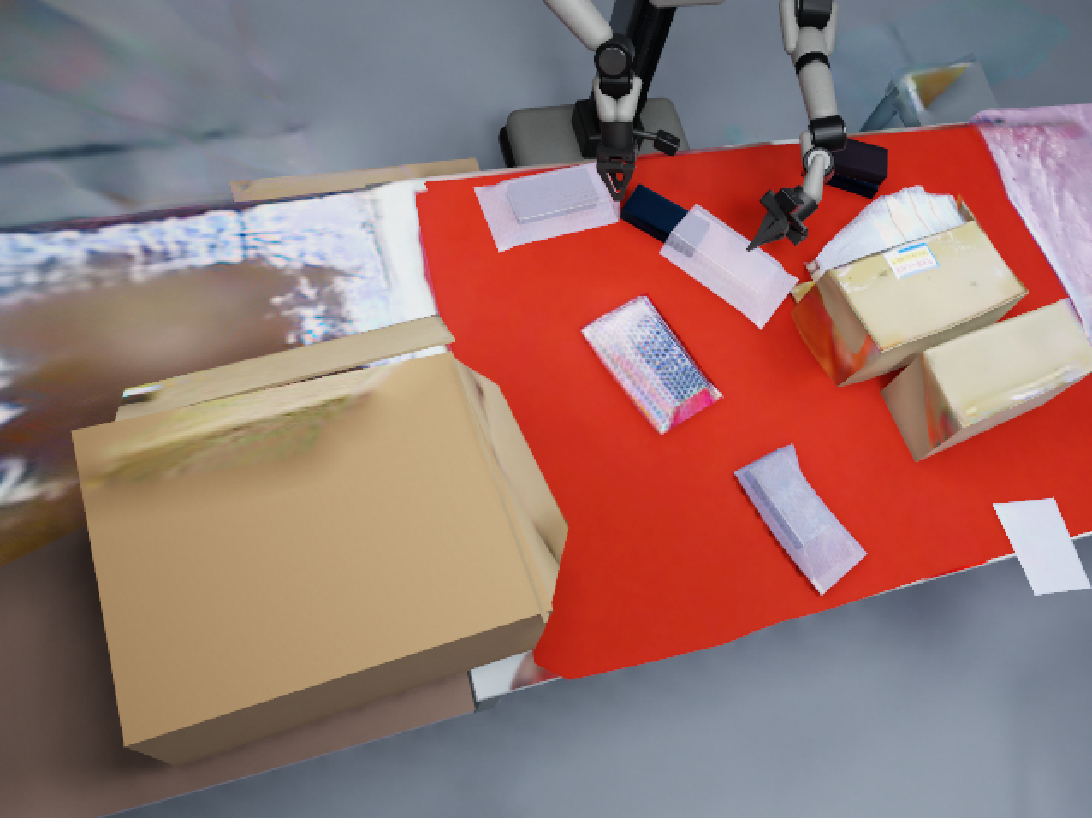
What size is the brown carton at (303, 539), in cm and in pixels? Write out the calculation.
Real span: about 56.6 cm
Endpoints: (99, 590), (545, 479)
Span in the image = sqrt((545 - 99)^2 + (590 - 479)^2) = 460 px
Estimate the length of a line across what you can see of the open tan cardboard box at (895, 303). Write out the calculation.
Real span: about 38.1 cm
Endpoints: (809, 350), (995, 249)
Span in the image = sqrt((995 - 809)^2 + (350 - 249)^2) = 212 px
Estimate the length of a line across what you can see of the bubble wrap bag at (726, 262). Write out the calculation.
Real span: about 23.8 cm
Endpoints: (676, 225), (780, 303)
Span in the image = sqrt((780 - 676)^2 + (303 - 225)^2) = 130 px
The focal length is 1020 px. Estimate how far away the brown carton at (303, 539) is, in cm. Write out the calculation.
Depth = focal length * real span / span in the image = 1020 * 56.6 / 460 = 125.5 cm
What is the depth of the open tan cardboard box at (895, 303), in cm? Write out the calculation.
Depth = focal length * real span / span in the image = 1020 * 38.1 / 212 = 183.3 cm
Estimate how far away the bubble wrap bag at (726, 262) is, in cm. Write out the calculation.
Depth = focal length * real span / span in the image = 1020 * 23.8 / 130 = 186.7 cm
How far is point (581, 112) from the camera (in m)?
2.582
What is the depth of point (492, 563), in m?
1.284
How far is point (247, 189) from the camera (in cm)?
226.8
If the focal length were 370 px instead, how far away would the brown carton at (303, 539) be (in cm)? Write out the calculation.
Depth = focal length * real span / span in the image = 370 * 56.6 / 460 = 45.5 cm
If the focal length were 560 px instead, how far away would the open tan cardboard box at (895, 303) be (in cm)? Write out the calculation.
Depth = focal length * real span / span in the image = 560 * 38.1 / 212 = 100.6 cm
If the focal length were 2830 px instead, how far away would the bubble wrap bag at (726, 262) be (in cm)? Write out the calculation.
Depth = focal length * real span / span in the image = 2830 * 23.8 / 130 = 518.1 cm
